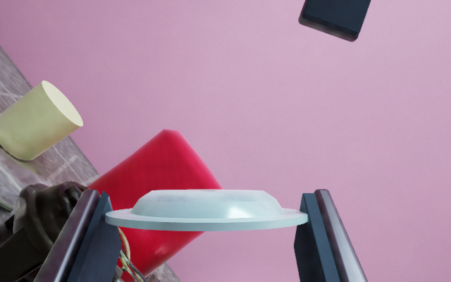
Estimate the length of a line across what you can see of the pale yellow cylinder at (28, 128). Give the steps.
Real span ≈ 10.3 cm
Edges: (4, 148), (67, 99)
Apparent span = √((67 − 4)² + (148 − 99)²) = 80 px
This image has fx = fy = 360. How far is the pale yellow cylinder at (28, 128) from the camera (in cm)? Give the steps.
Distance = focal length × real span / apparent span = 360 × 10.3 / 80 = 46.4 cm
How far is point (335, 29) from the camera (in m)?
0.13
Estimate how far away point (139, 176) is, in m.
0.47
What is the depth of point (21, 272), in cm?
29.9
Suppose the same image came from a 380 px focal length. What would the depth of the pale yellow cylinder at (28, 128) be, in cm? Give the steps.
Distance = focal length × real span / apparent span = 380 × 10.3 / 80 = 48.9 cm
